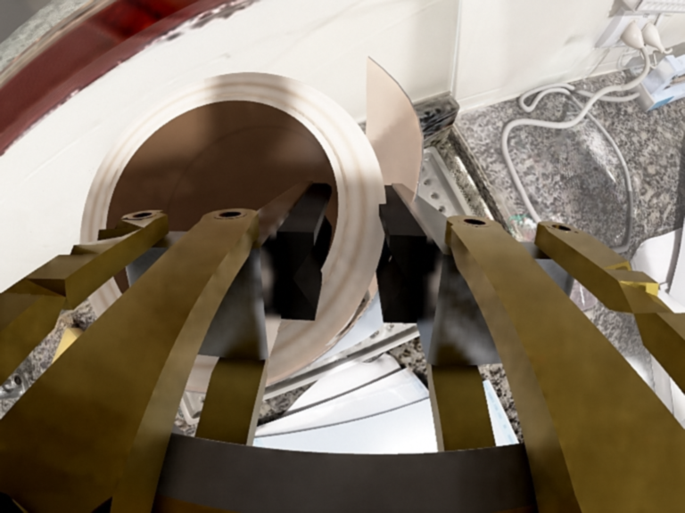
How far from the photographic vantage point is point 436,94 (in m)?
0.31

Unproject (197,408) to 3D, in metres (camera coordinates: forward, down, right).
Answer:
(0.326, 0.161, -0.154)

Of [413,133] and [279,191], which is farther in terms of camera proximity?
[279,191]

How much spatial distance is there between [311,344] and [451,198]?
0.31 metres

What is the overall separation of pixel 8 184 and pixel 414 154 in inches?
10.33

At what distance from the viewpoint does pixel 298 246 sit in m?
0.07

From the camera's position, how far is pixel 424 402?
0.31m

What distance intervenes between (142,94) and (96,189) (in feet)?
0.36

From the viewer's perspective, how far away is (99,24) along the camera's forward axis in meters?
0.13

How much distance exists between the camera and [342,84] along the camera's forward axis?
24.8cm

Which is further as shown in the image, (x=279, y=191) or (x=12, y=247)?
(x=12, y=247)

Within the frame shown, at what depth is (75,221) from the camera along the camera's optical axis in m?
0.24

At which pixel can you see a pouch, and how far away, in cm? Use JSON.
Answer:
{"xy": [398, 395], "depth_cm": 31.6}

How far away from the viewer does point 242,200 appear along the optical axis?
0.619 ft

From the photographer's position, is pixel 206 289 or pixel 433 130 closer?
pixel 206 289

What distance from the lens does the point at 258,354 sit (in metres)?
0.06

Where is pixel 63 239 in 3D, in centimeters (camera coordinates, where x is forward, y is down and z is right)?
(25.5, -1.6, -26.0)

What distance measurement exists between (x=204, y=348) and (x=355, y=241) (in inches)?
1.93
